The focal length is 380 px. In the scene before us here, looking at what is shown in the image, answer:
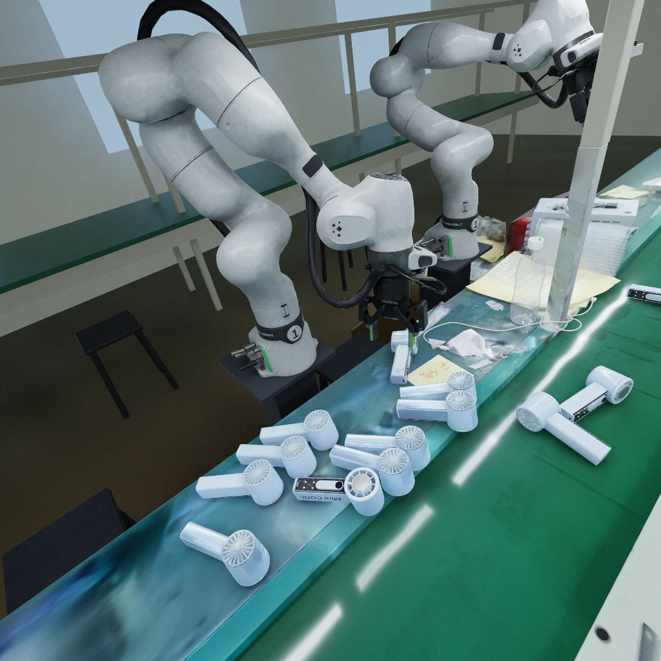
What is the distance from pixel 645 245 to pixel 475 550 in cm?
122.2

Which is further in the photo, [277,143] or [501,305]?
[501,305]

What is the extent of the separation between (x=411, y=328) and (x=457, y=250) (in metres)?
0.657

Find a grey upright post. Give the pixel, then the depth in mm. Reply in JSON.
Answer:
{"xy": [569, 266], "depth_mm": 871}

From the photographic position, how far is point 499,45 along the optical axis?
106.1cm

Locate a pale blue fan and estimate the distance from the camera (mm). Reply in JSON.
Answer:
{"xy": [400, 369], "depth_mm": 877}

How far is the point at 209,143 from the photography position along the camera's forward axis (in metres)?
0.733

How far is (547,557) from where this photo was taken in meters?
0.571

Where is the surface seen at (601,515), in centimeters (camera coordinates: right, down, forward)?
(43.5, 29.6, 60.7)

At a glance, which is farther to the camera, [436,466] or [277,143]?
[436,466]

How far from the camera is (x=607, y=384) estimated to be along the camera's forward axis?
756 mm

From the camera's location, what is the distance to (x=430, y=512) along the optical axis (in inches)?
25.69

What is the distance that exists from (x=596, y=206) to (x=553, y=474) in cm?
89.3

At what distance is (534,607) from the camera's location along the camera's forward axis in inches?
20.67

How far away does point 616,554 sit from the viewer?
561 millimetres

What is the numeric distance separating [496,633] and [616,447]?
0.406m

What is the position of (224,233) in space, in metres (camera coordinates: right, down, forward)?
(-0.255, -0.235, 0.914)

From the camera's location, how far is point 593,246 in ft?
3.629

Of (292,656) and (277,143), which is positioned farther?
(277,143)
